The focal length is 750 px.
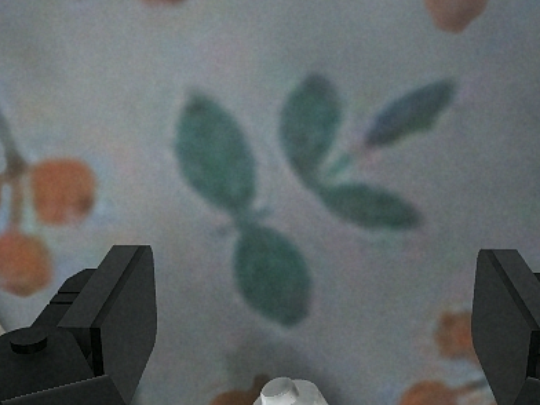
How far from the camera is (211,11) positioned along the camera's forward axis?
21.8 cm

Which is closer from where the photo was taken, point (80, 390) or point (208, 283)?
point (80, 390)

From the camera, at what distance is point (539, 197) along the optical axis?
0.752 ft

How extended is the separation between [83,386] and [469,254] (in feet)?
0.561

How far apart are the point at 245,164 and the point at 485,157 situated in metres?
0.074

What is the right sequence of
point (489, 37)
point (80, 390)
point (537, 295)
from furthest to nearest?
1. point (489, 37)
2. point (537, 295)
3. point (80, 390)

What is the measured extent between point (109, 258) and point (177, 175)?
0.096 meters

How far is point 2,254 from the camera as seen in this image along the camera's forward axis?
0.815 ft

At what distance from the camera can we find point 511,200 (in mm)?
230

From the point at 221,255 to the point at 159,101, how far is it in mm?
53

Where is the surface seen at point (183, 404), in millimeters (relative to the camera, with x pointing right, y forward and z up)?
(-30, 263, -70)

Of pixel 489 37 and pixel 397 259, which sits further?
pixel 397 259

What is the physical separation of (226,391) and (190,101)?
10.2cm

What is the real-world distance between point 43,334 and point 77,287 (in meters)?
0.030

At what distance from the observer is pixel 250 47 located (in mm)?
220

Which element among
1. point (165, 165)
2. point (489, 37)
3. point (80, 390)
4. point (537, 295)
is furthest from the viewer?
point (165, 165)

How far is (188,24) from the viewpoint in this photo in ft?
0.719

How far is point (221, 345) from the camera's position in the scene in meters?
0.255

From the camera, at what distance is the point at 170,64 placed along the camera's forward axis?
224mm

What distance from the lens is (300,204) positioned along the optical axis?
235 millimetres

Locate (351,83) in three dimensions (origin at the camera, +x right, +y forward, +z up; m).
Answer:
(0.024, 0.221, 0.035)

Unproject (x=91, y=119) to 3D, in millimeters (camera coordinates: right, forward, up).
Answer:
(-53, 231, 25)

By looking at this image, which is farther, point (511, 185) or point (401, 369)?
point (401, 369)
